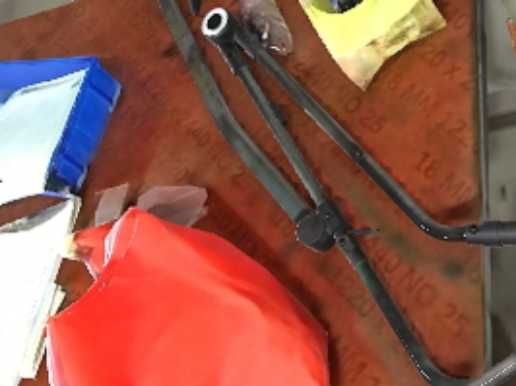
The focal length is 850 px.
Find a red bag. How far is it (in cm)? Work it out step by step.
Position in the image: (196, 313)
Endpoints: (50, 381), (325, 330)
Apparent span = sqrt((325 - 50)^2 + (381 - 330)^2) = 280 px
Physical span: about 35.7 cm
Distance = focal length * physical span / apparent span = 850 * 35.7 / 280 = 108.4 cm
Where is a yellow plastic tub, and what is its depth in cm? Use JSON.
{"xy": [361, 28], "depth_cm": 109.2}
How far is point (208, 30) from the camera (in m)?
1.26
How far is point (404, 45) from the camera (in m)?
1.11
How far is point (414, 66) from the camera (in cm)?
114.2
